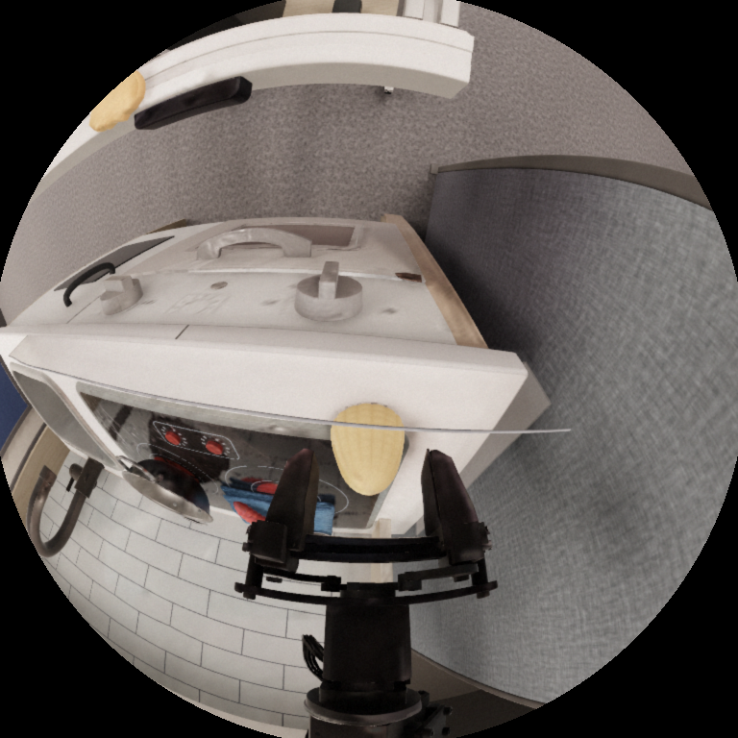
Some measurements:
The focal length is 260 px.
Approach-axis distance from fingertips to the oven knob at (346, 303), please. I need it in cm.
Roughly 6.5 cm
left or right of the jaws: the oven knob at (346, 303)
Left
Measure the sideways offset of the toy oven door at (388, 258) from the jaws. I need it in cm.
Right by 1.8 cm
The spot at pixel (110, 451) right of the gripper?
No
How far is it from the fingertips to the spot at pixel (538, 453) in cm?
Roughly 16.3 cm
